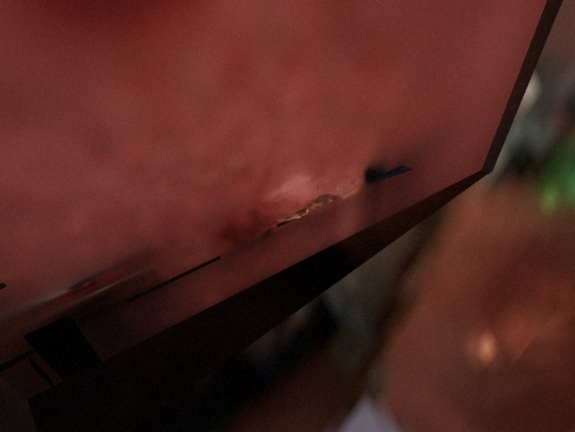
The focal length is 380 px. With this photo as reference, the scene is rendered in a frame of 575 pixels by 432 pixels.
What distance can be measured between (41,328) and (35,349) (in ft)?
0.407

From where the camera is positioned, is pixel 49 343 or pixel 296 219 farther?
pixel 296 219

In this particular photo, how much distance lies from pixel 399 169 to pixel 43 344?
2.362 m

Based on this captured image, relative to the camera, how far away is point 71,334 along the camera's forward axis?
1903 millimetres

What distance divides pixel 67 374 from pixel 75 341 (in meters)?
0.231

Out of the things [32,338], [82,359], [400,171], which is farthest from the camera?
[400,171]

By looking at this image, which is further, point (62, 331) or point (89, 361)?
point (89, 361)

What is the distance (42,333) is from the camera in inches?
70.31

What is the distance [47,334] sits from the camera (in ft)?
5.929

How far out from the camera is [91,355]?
81.19 inches

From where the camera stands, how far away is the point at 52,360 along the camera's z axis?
6.258ft

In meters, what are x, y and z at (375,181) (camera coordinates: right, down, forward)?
(0.609, -0.241, 2.635)

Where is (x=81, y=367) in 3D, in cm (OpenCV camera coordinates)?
(-111.5, 81.6, 205.7)

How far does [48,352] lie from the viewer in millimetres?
1864

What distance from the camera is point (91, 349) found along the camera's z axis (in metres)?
2.040

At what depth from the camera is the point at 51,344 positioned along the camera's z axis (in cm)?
185.2

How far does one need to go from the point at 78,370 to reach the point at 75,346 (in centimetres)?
20.1

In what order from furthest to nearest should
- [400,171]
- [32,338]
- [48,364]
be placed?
1. [400,171]
2. [48,364]
3. [32,338]

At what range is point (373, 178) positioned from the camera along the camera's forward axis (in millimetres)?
2635

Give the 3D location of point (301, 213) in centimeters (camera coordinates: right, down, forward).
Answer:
(8.7, -1.6, 239.4)

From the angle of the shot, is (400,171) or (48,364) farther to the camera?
(400,171)

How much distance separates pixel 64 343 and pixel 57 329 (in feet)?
0.373

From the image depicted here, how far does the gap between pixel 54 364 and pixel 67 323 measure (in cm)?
26.2
